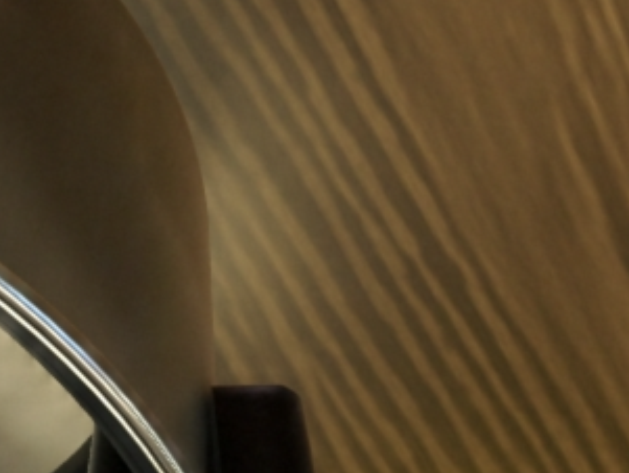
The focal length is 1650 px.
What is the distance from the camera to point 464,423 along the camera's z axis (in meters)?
0.198

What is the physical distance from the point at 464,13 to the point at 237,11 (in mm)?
23

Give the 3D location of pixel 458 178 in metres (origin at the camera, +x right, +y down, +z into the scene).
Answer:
(0.016, -0.006, 0.182)

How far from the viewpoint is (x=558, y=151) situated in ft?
0.594

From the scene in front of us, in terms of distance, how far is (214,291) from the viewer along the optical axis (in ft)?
0.610

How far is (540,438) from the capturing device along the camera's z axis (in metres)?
0.200

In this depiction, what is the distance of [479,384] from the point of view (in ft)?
0.641

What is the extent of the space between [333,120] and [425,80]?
0.034ft

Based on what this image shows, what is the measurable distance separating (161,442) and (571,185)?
101 millimetres

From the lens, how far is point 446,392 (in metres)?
0.195

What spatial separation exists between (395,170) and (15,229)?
0.088 m

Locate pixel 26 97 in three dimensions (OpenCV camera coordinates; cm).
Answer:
(-2.0, -1.0, 11.2)

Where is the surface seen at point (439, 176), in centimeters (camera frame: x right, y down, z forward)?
(1.3, -0.6, 18.1)

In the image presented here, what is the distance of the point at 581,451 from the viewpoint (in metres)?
0.201

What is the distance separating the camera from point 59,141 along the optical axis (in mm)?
112

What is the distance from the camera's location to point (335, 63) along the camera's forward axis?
174mm

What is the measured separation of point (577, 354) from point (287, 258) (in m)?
0.036
